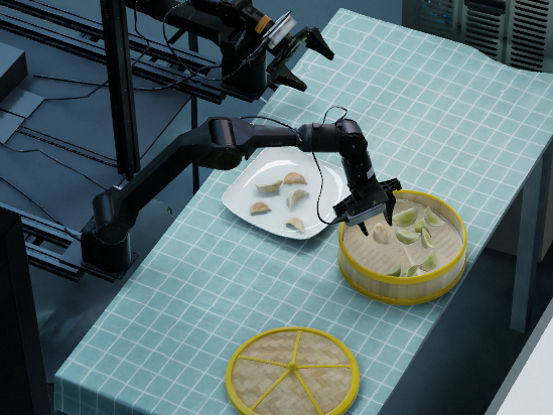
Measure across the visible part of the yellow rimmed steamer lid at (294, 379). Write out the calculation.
Physical span ≈ 25.9 cm
Edges: (224, 379), (359, 379)
Apparent span = 359 - 224 = 135 px
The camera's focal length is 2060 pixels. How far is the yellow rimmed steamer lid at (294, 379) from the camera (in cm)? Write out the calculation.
Depth = focal length × physical span / apparent span = 2060 × 25.9 / 135 = 395.2 cm
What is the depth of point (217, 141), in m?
3.956
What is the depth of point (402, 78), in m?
4.574
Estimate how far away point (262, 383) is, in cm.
394.2
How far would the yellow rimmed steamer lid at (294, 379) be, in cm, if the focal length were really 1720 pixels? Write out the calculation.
Depth = focal length × physical span / apparent span = 1720 × 25.9 / 135 = 330.0 cm
